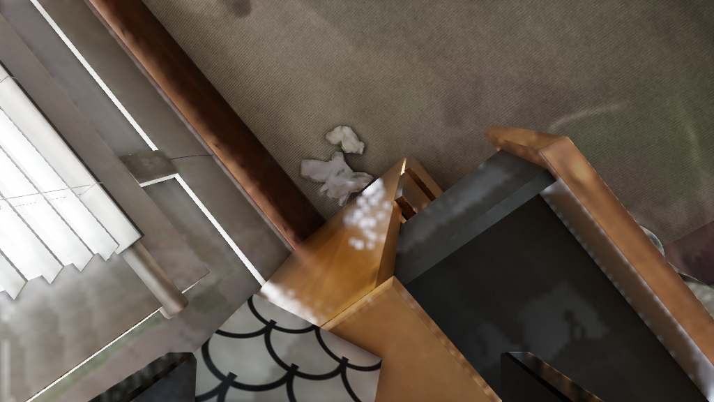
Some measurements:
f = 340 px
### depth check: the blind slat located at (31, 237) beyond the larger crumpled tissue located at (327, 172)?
no

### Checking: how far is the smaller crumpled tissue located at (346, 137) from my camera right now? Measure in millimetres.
989 mm from the camera.

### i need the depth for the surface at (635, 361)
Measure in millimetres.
414 mm, roughly.

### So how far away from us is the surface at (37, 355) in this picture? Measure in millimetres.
Estimated at 425 mm.

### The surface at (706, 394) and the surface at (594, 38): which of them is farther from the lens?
The surface at (594, 38) is more distant.

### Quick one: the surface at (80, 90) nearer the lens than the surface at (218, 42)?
yes

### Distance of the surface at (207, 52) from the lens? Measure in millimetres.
Around 1026 mm.

